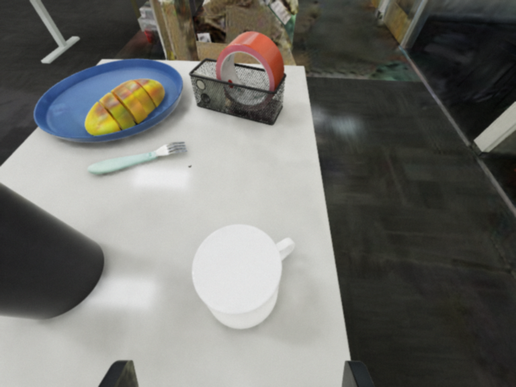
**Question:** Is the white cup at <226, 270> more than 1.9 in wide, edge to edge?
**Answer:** Yes

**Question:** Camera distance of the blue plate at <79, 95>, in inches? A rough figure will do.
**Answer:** 16 in

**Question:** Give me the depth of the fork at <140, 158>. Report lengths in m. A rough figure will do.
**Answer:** 0.32 m

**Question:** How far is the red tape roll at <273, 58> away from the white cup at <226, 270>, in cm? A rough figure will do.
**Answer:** 30 cm

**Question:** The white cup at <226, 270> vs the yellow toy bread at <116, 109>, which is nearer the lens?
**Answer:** The white cup

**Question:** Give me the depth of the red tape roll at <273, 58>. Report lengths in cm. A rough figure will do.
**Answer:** 32 cm

